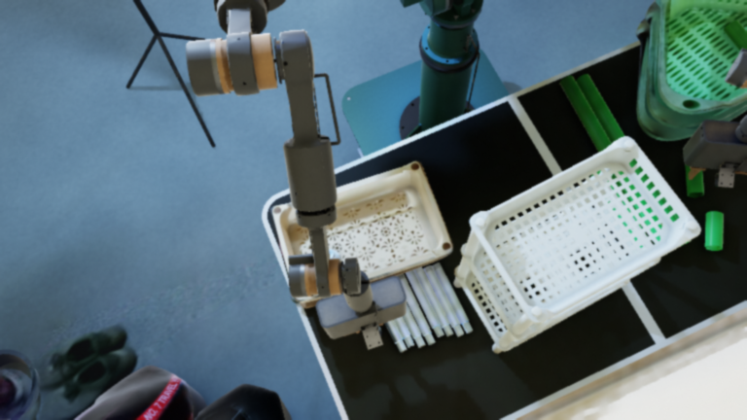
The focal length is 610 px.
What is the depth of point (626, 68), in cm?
134.7
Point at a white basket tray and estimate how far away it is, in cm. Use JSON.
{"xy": [622, 270], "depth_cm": 85.3}
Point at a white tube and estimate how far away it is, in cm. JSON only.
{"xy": [416, 313], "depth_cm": 116.2}
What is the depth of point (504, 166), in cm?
127.9
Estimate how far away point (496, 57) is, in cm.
224.7
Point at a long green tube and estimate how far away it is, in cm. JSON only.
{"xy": [599, 109], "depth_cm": 128.4}
